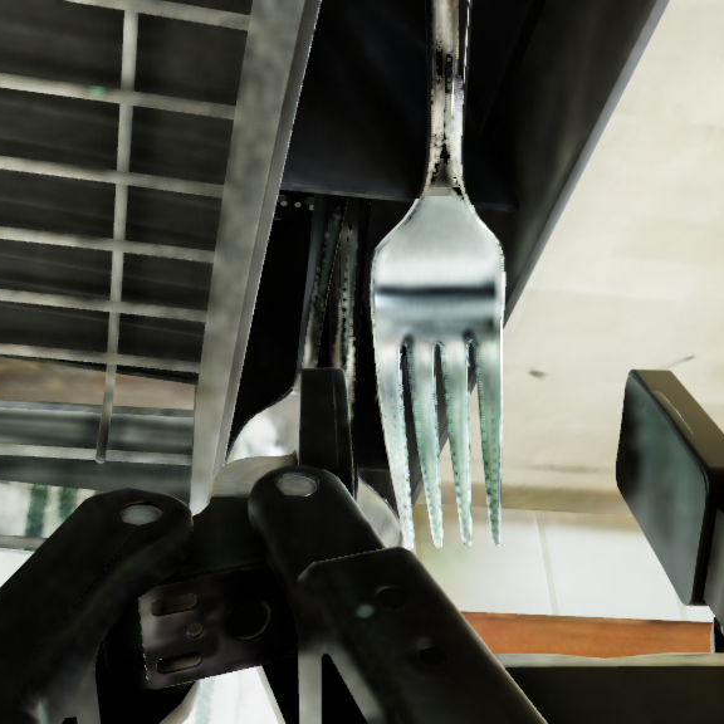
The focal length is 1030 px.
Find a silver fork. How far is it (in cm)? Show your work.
Pixel: (435, 285)
Endpoints: (369, 275), (504, 275)
Span in pixels = 504 − 369 = 135 px
True span ≈ 2.7 cm
Depth = focal length × true span / span in pixels = 1030 × 2.7 / 135 = 20.6 cm
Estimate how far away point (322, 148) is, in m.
0.20
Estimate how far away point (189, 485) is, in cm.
38.5
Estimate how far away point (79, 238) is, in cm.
33.4
